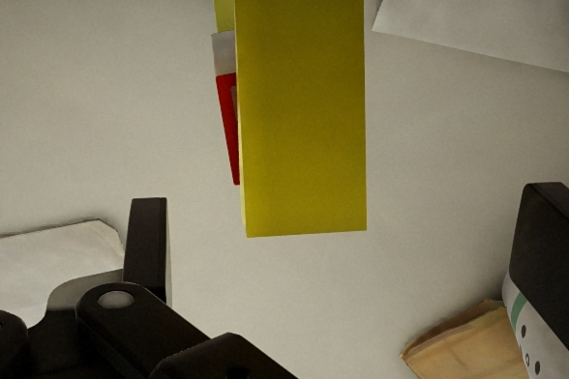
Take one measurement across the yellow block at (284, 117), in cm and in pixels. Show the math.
Real span ≈ 2.9 cm
Endpoints: (238, 119), (365, 116)
Apparent span = √((365 − 238)² + (119 − 116)²) = 127 px
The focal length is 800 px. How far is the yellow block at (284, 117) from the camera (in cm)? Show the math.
Distance = focal length × real span ÷ apparent span = 800 × 2.9 ÷ 127 = 18.3 cm
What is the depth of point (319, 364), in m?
0.450
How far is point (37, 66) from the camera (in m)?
0.345
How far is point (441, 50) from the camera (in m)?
0.345
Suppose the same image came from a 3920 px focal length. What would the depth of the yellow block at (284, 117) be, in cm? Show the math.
Distance = focal length × real span ÷ apparent span = 3920 × 2.9 ÷ 127 = 89.5 cm
